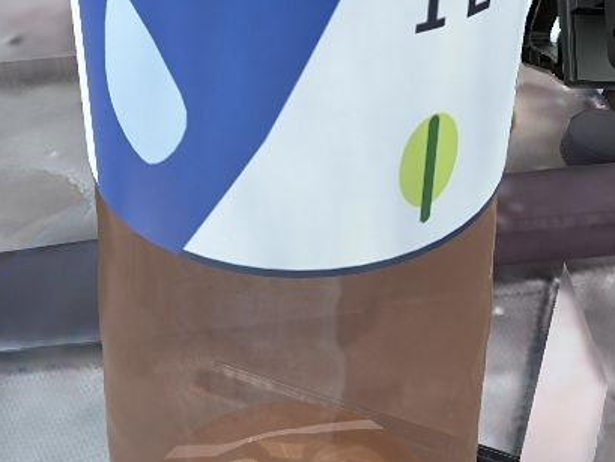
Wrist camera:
<question>The spot at pixel <560, 206> or the spot at pixel <572, 42>, farther from camera?</question>
<answer>It's the spot at pixel <560, 206>.</answer>
<question>The long flat stick @ <561, 381> or the spot at pixel <190, 139>, farther from camera?</question>
<answer>It's the long flat stick @ <561, 381>.</answer>
<question>The spot at pixel <292, 69> or the spot at pixel <569, 355>, farther from camera?</question>
<answer>It's the spot at pixel <569, 355>.</answer>
<question>Give me the depth of the spot at pixel <444, 220>.</question>
<answer>Depth: 15.1 cm.</answer>
<question>The long flat stick @ <561, 381> from the spot at pixel <292, 69>, distance?</question>
<answer>Around 20.5 cm.</answer>
<question>how far between the spot at pixel <569, 355> and the spot at pixel <572, 42></question>
<answer>Somewhere around 9.4 cm.</answer>
<question>For this image, determine the depth of the spot at pixel <95, 50>.</question>
<answer>Depth: 14.2 cm.</answer>
